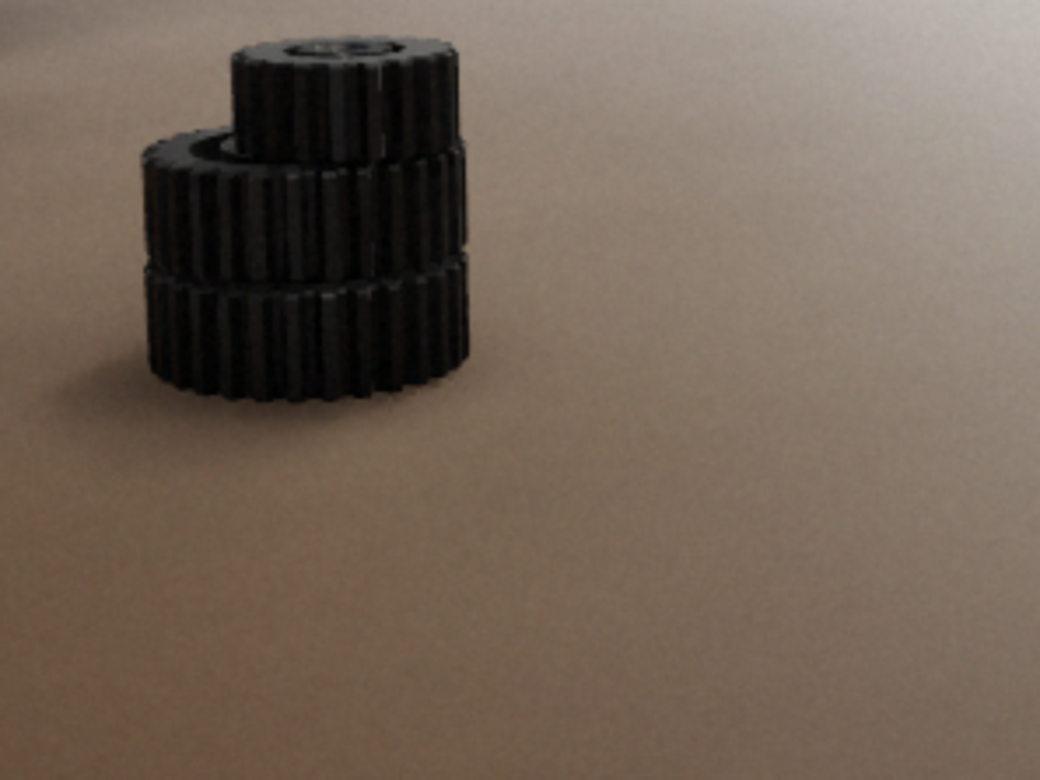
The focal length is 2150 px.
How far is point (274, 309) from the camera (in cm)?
20.1
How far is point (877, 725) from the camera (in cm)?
13.2
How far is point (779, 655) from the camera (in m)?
0.143
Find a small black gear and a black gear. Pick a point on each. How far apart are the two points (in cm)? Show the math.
Small black gear: at (418, 85), depth ≈ 20.4 cm
Black gear: at (271, 225), depth ≈ 20.2 cm
Offset across the image ≈ 1.9 cm
Depth offset = 20.4 − 20.2 = 0.2 cm
Distance = √(offset across the image² + depth offset²) = √(1.9² + 0.2²) = 1.9 cm
